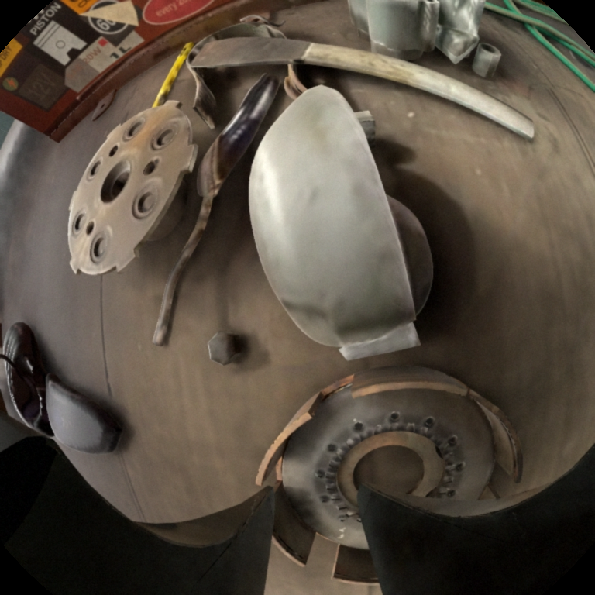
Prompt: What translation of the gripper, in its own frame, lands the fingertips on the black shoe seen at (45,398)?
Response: Left by 0.254m; down by 0.034m; forward by 0.064m

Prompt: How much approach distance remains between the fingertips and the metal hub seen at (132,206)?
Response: 0.038m

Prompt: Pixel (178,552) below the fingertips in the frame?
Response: Yes

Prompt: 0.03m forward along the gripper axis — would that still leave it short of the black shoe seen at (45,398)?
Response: Yes

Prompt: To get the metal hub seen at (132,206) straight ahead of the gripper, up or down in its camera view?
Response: Up

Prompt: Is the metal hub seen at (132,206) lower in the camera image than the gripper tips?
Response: No

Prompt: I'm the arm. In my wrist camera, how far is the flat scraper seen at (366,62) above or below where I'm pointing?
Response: Up by 0.209m

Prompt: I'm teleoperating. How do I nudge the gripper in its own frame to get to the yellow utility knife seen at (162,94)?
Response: Left by 0.129m; up by 0.239m; forward by 0.124m

